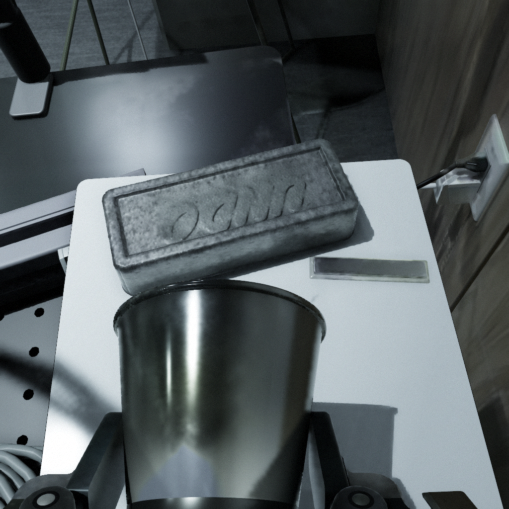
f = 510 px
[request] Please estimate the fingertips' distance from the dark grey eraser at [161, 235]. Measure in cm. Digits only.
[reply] 11.7
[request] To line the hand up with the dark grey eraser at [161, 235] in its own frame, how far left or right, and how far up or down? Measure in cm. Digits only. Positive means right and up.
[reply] -3.5, 4.5
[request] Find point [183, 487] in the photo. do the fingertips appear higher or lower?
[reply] higher
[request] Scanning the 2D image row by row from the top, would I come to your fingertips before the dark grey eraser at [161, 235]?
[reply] no
